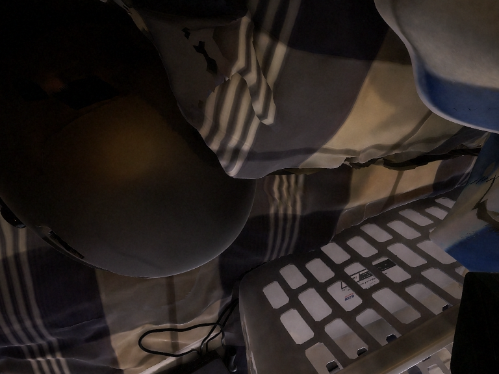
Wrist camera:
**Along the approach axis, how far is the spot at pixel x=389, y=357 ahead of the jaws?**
24.4 cm.

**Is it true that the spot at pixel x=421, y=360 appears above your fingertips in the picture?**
No.

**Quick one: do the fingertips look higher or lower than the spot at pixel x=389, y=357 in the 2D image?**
Higher.

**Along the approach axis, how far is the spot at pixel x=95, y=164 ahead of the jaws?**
19.9 cm.

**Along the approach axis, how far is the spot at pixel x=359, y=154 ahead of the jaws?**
24.1 cm.

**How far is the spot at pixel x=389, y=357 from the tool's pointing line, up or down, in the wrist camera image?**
21.3 cm down.

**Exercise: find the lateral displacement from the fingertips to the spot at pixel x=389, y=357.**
13.1 cm to the right.

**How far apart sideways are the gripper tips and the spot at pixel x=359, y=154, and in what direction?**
9.0 cm to the right.

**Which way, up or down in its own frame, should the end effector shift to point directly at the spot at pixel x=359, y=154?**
Down.

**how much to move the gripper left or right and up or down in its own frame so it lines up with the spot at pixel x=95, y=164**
9.5 cm to the left; 2.6 cm down.

